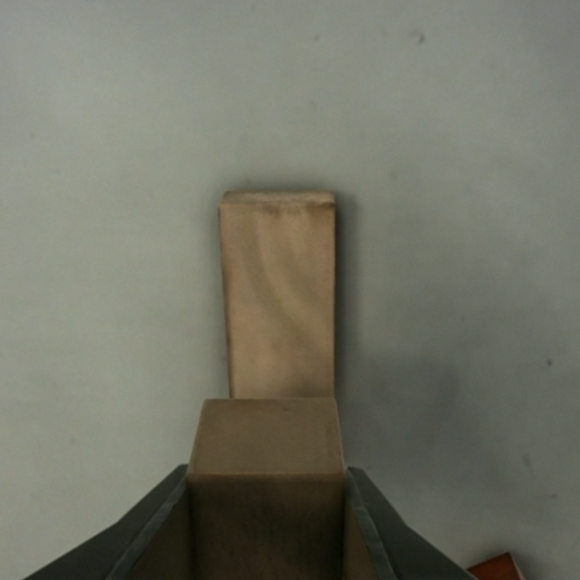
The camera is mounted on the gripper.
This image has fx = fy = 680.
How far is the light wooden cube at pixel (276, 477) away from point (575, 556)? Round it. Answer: Estimated: 0.16 metres.
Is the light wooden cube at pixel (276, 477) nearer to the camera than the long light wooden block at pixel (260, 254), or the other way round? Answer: The light wooden cube sits closer.
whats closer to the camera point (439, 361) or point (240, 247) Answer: It's point (240, 247).
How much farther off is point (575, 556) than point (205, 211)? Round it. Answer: Point (575, 556) is 0.04 metres farther back.
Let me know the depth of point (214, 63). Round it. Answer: Close to 0.18 metres.
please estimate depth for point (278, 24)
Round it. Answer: Looks like 0.17 metres.
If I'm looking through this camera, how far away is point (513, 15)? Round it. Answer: Depth: 0.17 metres.
